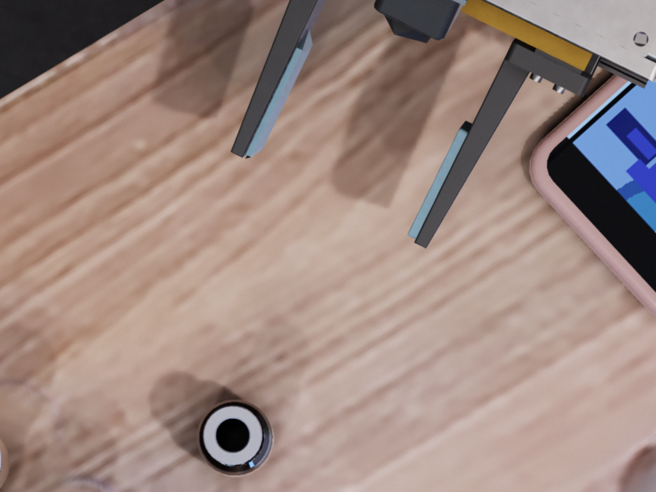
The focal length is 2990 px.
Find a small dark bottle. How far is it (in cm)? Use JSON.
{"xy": [243, 438], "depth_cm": 100.5}
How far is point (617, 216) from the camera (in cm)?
100.2
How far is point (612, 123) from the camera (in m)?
1.006
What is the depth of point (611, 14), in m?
0.924
